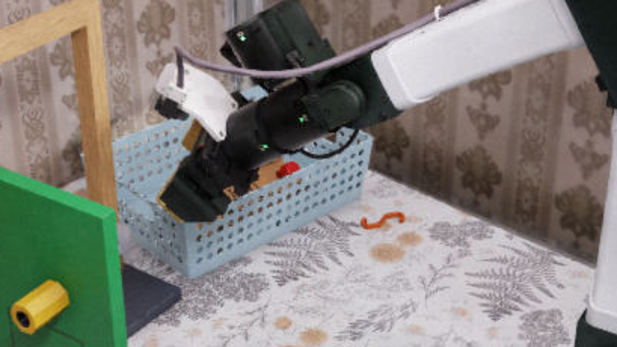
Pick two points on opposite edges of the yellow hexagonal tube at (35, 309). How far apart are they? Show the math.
True span ≈ 4.2 cm
Endpoints: (16, 324), (63, 289)
Apparent span = √((63 - 16)² + (324 - 289)²) = 59 px
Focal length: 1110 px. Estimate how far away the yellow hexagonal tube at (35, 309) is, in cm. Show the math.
Distance from the camera = focal length · true span / apparent span = 1110 · 4.2 / 59 = 79.0 cm
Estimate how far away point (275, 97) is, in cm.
99.5
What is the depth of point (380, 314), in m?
1.164
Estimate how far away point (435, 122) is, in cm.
141.0
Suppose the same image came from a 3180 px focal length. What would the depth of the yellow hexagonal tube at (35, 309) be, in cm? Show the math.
Distance from the camera = focal length · true span / apparent span = 3180 · 4.2 / 59 = 226.4 cm
